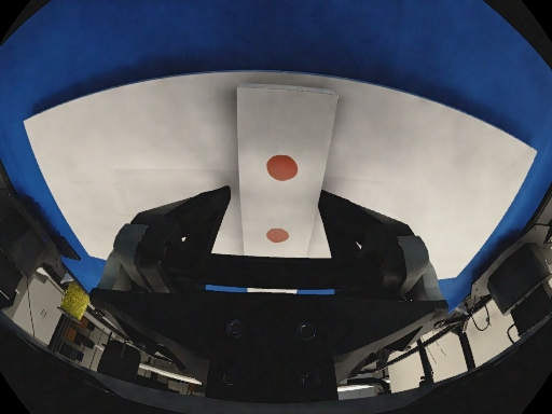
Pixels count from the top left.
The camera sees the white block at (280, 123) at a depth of 4.6in.
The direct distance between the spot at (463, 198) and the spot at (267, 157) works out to 7.5in.
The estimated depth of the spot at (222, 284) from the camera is 3.4in.
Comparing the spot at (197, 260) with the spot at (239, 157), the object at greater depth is the spot at (239, 157).
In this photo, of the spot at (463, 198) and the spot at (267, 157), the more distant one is the spot at (463, 198).
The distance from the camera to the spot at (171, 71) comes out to 4.9in.
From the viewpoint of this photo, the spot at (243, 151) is 5.1in away.
